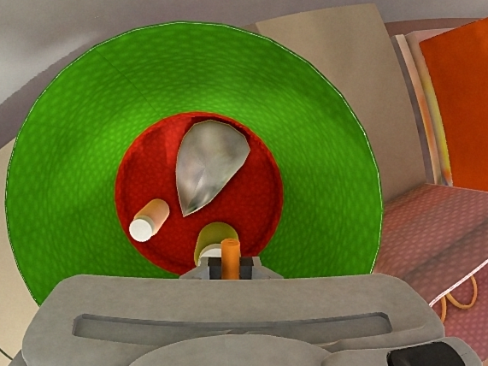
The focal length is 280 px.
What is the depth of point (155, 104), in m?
0.296
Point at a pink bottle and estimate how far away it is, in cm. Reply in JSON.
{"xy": [161, 212], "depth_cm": 35.1}
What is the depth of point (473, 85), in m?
0.290
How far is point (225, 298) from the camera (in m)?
0.129
